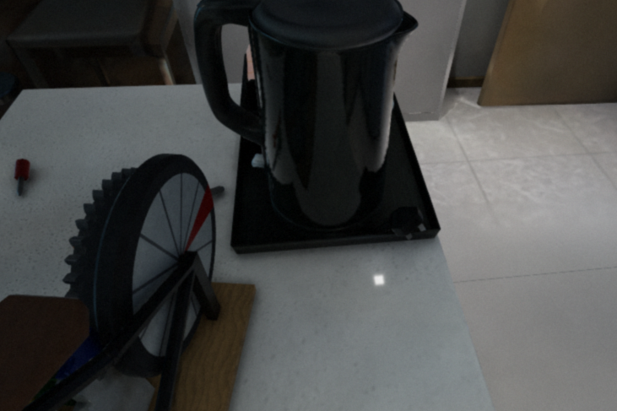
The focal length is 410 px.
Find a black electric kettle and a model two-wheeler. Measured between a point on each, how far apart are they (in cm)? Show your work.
Black electric kettle: pixel (327, 85), depth ≈ 33.4 cm
Model two-wheeler: pixel (153, 226), depth ≈ 28.7 cm
Offset in the image plane ≈ 16.3 cm
Depth offset = 33.4 - 28.7 = 4.7 cm
Total distance = √(offset in the image plane² + depth offset²) = √(16.3² + 4.7²) = 17.0 cm
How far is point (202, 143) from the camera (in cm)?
59.4
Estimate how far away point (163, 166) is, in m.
0.299
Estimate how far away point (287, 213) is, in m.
0.467
